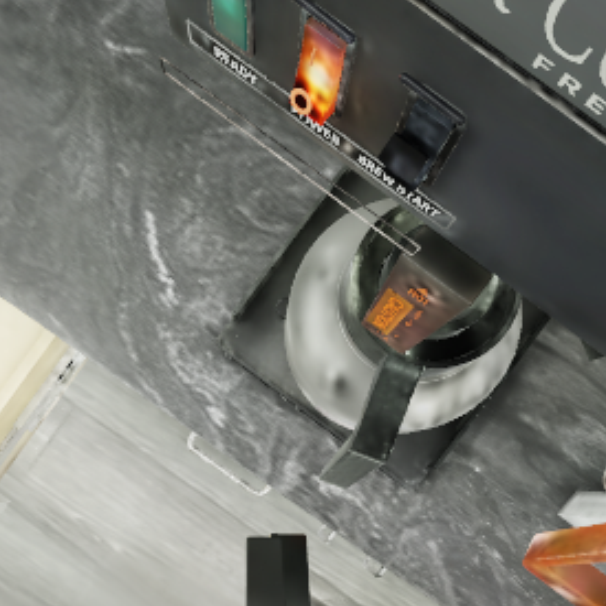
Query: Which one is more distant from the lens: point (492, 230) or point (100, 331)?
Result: point (100, 331)
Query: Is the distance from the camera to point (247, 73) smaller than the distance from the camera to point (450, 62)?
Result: no
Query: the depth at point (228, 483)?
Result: 1281mm
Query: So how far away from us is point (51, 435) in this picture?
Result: 1282mm
